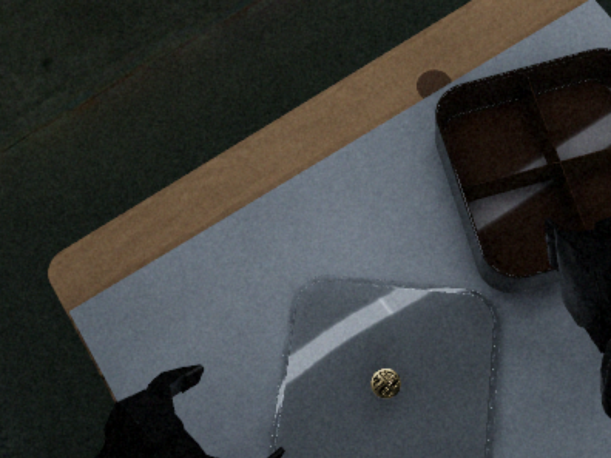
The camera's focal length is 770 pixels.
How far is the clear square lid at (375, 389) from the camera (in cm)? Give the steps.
Actual size ≈ 25.1 cm
Endpoints: (277, 379), (495, 403)
Apparent size = √((495 − 277)² + (403 − 379)²) = 219 px
Distance from the camera = focal length × actual size / apparent size = 770 × 25.1 / 219 = 88.3 cm
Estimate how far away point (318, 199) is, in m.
0.972
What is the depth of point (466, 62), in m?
1.046
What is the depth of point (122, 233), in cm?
98.6
